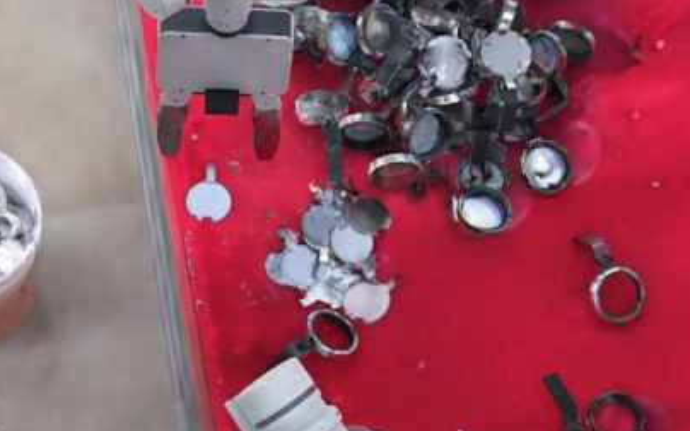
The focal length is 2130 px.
What is the distance between the camera and the round flat disc located at x=209, y=194? In m, please. Leave out the unit.
Answer:
2.68
What is the distance between the camera and point x=538, y=88? In m, please. Leave out the unit.
Answer:
2.74
What is the distance between the camera and point x=357, y=240? In m, please. Leave out the unit.
Answer:
2.65
